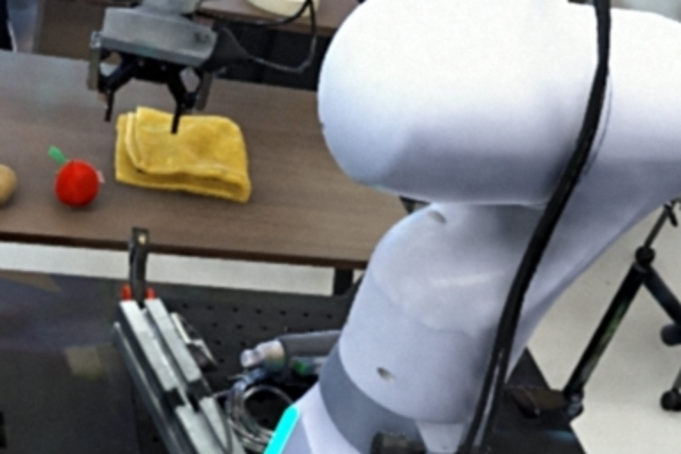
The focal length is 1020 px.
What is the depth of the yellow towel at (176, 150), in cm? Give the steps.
Physical size ≈ 17.5 cm
Edge pixels: (116, 141), (248, 162)
Size in pixels = √((248 - 116)² + (162 - 141)²) = 134 px
Depth = focal length × physical size / size in pixels = 1020 × 17.5 / 134 = 133.2 cm
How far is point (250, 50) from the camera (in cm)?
227.7
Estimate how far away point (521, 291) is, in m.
0.565
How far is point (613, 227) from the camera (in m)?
0.571
